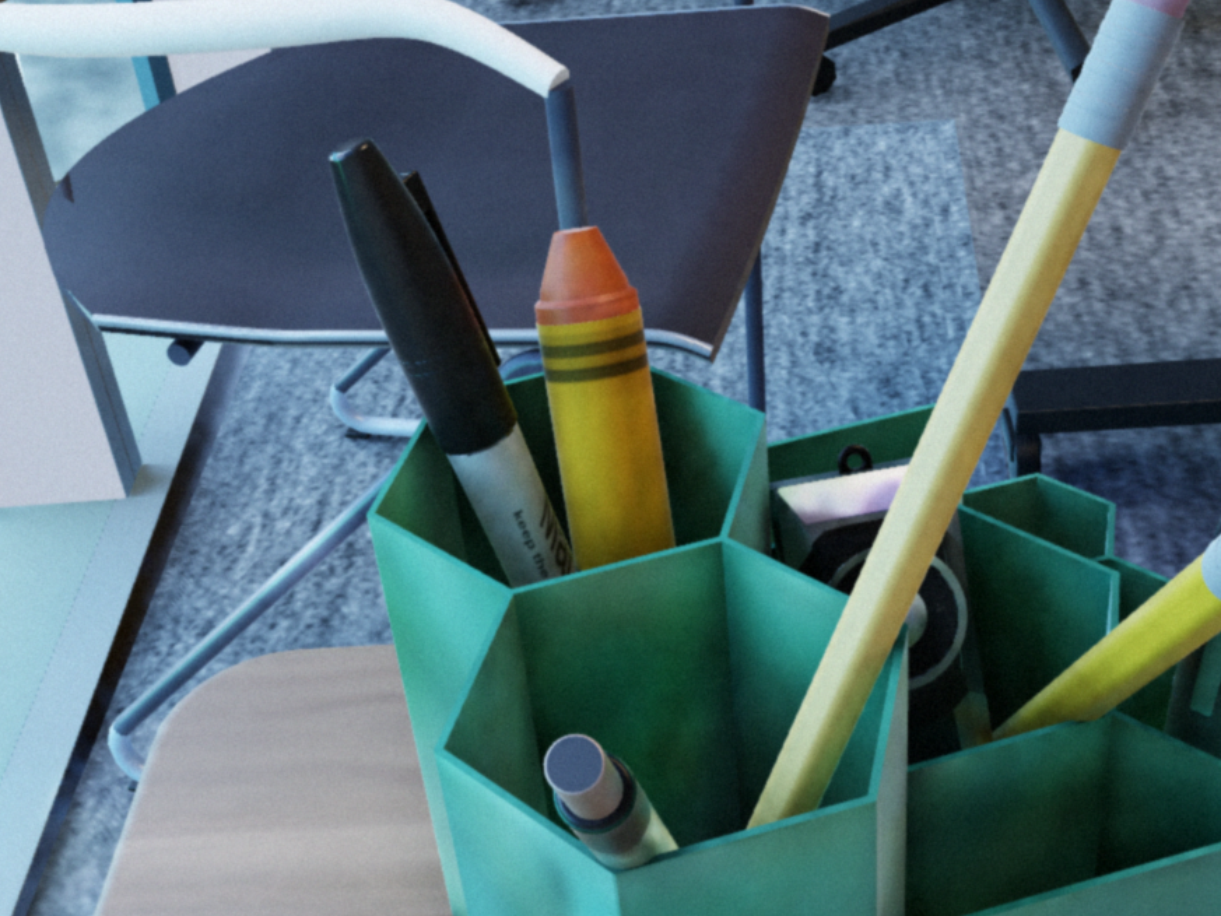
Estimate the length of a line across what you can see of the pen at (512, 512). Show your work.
True size ≈ 1.1 cm
Edges: (482, 527), (547, 496)
Apparent size = √((547 − 482)² + (527 − 496)²) = 72 px
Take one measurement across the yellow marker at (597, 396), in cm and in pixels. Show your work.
True size ≈ 1.6 cm
Edges: (549, 404), (653, 387)
Apparent size = √((653 − 549)² + (404 − 387)²) = 105 px
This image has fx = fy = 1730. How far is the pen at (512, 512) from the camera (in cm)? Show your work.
Distance from the camera = focal length × true size ÷ apparent size = 1730 × 1.1 ÷ 72 = 26.4 cm
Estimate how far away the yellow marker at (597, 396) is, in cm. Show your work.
Distance from the camera = focal length × true size ÷ apparent size = 1730 × 1.6 ÷ 105 = 26.4 cm
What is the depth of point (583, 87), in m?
1.344
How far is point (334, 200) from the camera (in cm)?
125.6
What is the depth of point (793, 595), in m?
0.226
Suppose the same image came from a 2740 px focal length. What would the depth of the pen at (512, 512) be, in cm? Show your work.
Distance from the camera = focal length × true size ÷ apparent size = 2740 × 1.1 ÷ 72 = 41.9 cm
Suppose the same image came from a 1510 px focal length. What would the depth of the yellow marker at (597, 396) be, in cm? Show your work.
Distance from the camera = focal length × true size ÷ apparent size = 1510 × 1.6 ÷ 105 = 23.0 cm
